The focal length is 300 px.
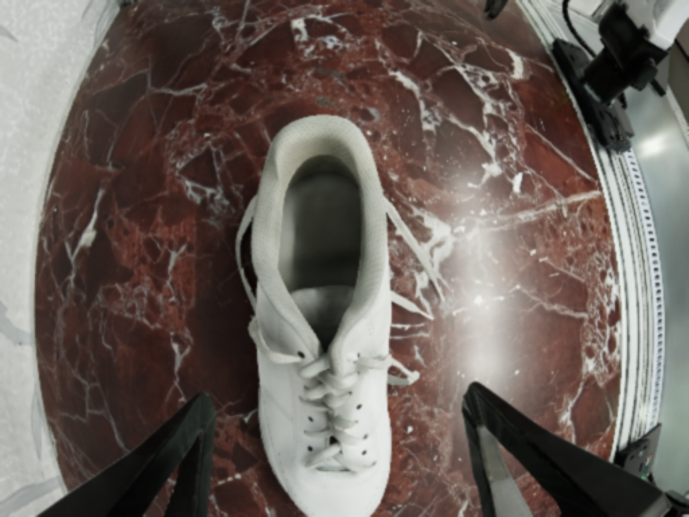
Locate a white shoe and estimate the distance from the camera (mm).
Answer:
(331, 299), 167 mm

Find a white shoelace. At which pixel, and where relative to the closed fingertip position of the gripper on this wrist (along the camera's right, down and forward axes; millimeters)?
(413,241), offset (60, -66, 153)

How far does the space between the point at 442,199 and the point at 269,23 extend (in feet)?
0.989

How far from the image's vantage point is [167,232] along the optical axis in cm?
24.0

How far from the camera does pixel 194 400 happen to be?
8.4 centimetres

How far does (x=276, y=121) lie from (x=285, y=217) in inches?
4.79

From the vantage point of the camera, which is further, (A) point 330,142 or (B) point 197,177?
(B) point 197,177

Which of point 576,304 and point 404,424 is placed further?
point 576,304

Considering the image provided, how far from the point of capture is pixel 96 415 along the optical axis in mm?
204

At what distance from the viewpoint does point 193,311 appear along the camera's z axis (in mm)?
231

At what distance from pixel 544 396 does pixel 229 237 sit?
1.108 ft

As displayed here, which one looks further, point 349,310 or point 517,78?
point 517,78

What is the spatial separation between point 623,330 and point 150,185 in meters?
0.558

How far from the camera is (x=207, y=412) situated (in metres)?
0.088

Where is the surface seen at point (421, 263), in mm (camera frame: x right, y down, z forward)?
(65, 4, 247)

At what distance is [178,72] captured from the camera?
0.270 metres

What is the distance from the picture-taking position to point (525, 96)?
29.2 cm

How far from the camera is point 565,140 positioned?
0.286m

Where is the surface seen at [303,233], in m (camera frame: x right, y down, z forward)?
(-0.027, -0.017, 0.199)
